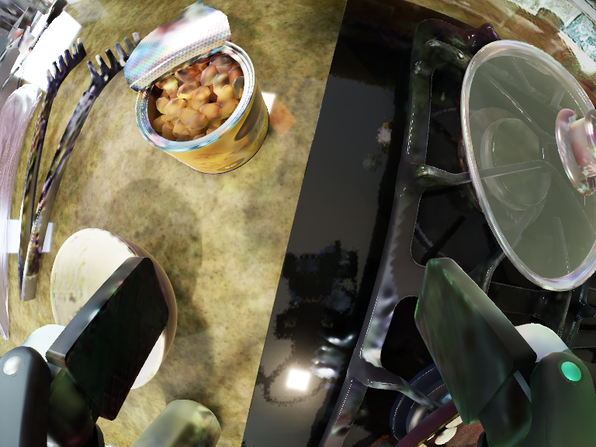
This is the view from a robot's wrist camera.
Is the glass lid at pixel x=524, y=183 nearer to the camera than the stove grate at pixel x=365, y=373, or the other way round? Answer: the glass lid
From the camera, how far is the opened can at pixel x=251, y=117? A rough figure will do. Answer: about 6 inches
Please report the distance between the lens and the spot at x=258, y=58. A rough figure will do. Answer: about 8 inches
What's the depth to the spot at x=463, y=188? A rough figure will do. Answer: about 8 inches
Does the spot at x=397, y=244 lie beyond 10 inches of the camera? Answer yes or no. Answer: no
